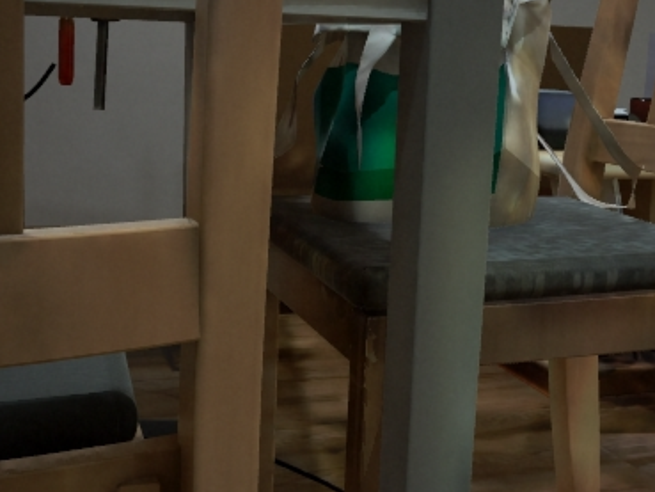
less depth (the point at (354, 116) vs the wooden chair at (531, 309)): The wooden chair at (531, 309)
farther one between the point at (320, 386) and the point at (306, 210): The point at (320, 386)
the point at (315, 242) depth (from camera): 104.7 cm
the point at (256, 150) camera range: 50.8 cm
